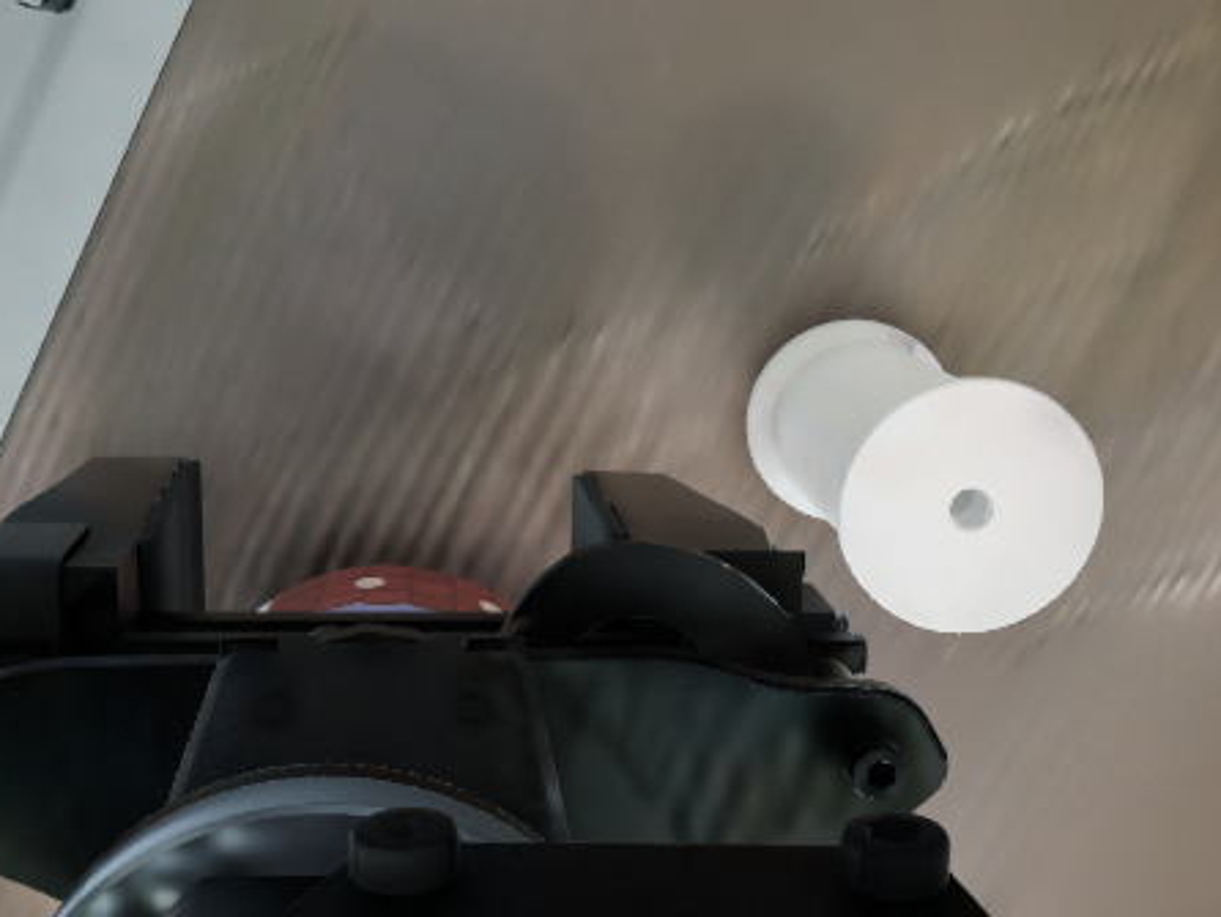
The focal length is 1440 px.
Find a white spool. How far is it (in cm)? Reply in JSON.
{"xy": [1003, 474], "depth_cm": 16.5}
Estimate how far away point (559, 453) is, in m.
0.217
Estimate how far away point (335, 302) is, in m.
0.212
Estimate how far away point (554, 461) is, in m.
0.217
